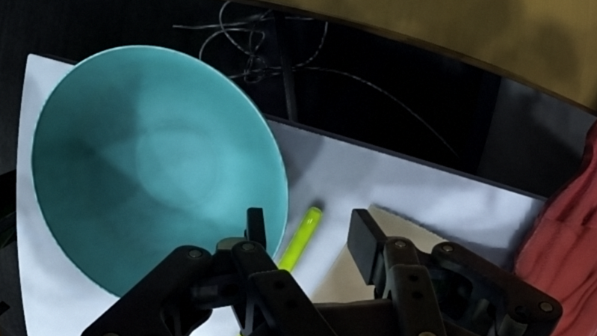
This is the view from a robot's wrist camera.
**Question:** If I want the fingers aimed exactly at pixel column 124, row 95, how do I shift them without going forward, in inches?
**Answer:** 4.6 in to the left, then 2.3 in up

**Question:** Identify whether the end effector should move up or down in the wrist image to point at the yellow green pencil.
**Answer:** down

**Question:** To get my fingers lined up with pixel column 158, row 193, which way and how far do I move sideways, in inches?
**Answer:** 3.8 in to the left

